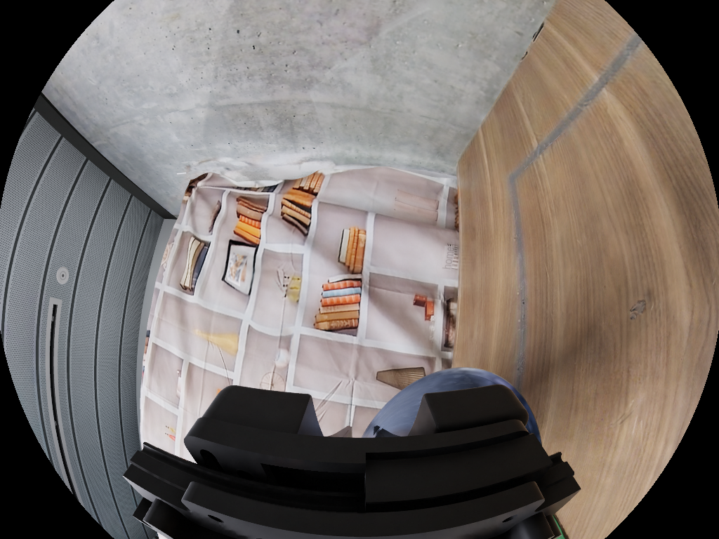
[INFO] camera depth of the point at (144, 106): 46.2 cm
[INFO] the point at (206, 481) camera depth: 2.5 cm
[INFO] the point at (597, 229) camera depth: 19.8 cm
